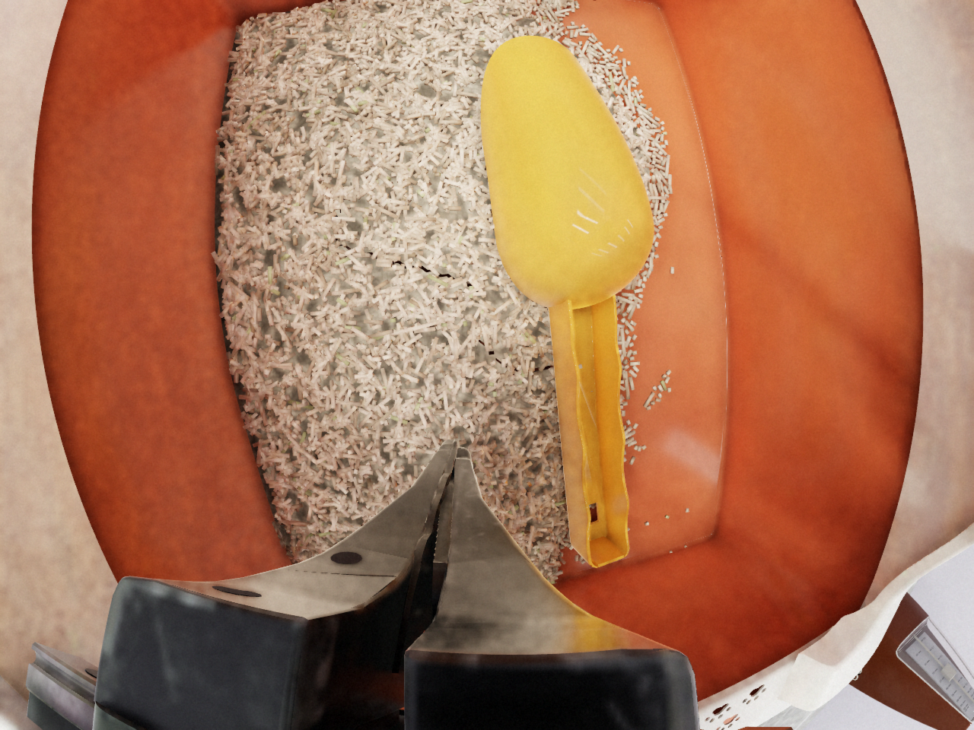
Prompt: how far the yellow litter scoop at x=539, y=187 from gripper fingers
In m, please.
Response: Around 0.085 m, I'd say.

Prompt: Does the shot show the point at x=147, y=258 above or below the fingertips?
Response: In the shot, the point at x=147, y=258 is above the fingertips.

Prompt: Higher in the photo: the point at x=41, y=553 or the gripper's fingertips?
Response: In the photo, the gripper's fingertips appear higher than the point at x=41, y=553.

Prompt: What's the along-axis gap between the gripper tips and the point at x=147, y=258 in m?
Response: 0.023 m or so.

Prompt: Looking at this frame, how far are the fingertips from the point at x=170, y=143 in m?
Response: Something like 0.147 m.

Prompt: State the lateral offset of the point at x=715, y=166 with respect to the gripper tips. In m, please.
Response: 0.123 m right.

